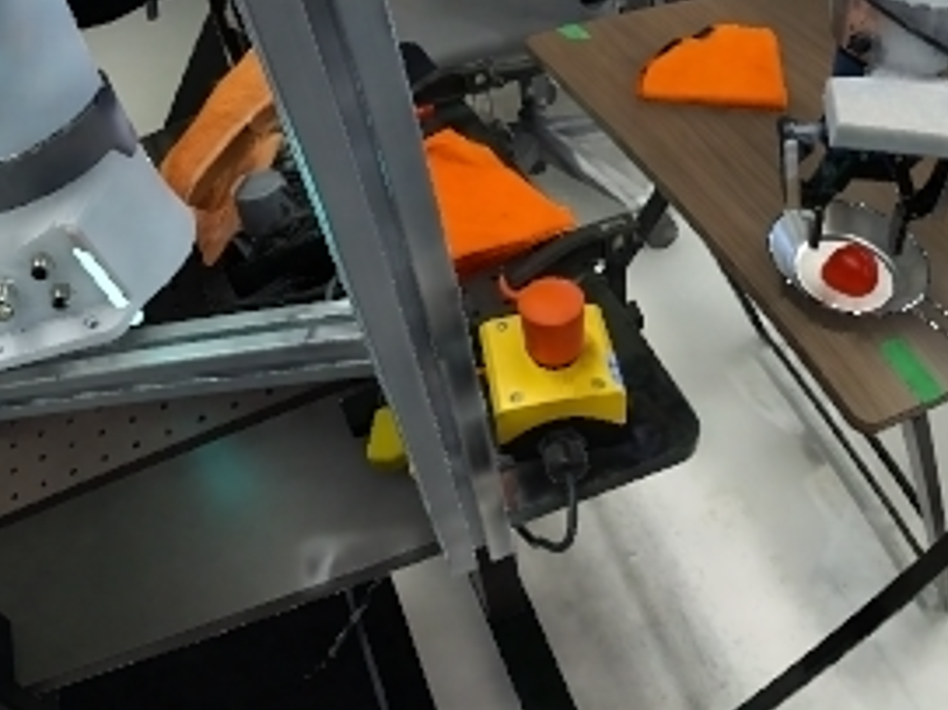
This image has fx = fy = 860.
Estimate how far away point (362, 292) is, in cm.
30.3
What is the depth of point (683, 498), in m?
1.32
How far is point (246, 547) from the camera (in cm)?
53.4
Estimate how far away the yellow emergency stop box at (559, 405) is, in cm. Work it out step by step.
Physical span ~ 11.3 cm
Edges: (537, 280), (572, 475)
Span in pixels = sqrt((572 - 537)**2 + (475 - 280)**2) = 198 px
Depth = focal length * physical span / span in pixels = 860 * 11.3 / 198 = 49.1 cm
